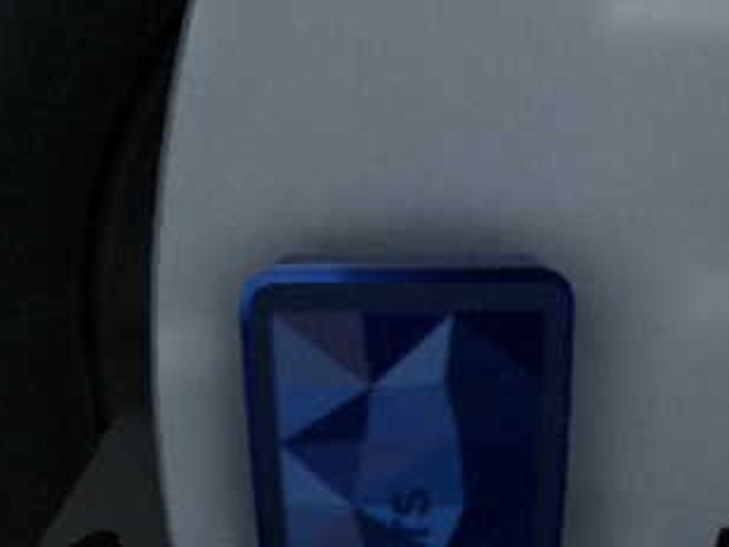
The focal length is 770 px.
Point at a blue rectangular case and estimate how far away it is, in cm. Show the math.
Position in the image: (451, 531)
Opposite edges: (254, 504), (565, 504)
Span in pixels = 565 − 254 = 311 px
Actual span ≈ 4.7 cm
Depth = focal length × actual span ÷ span in pixels = 770 × 4.7 ÷ 311 = 11.6 cm
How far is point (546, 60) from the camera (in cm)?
12.1
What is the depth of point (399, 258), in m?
0.12
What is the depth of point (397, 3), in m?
0.12
